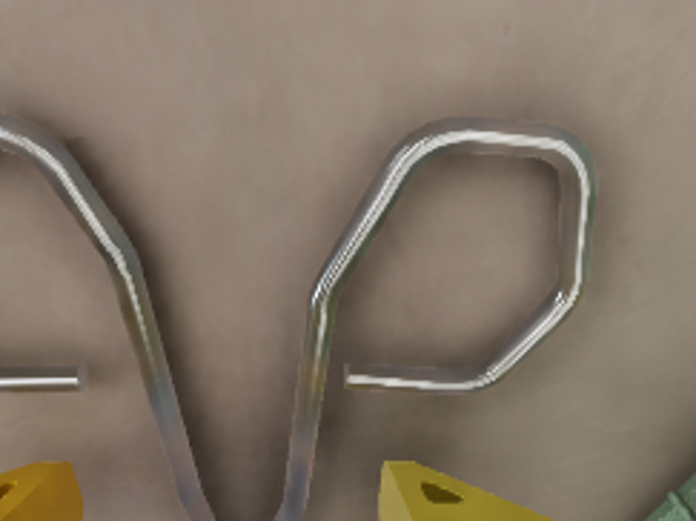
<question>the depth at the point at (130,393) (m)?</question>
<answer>Looks like 0.095 metres.</answer>
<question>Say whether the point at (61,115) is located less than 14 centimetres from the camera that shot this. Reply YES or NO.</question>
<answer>YES</answer>
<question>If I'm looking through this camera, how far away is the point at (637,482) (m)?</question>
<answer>Depth: 0.122 metres.</answer>
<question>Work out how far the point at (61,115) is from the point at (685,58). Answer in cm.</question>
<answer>Close to 8.5 centimetres.</answer>
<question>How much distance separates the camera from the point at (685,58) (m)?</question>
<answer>It's roughly 0.080 metres from the lens.</answer>
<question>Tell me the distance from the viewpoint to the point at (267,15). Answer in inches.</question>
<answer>It's about 2.8 inches away.</answer>
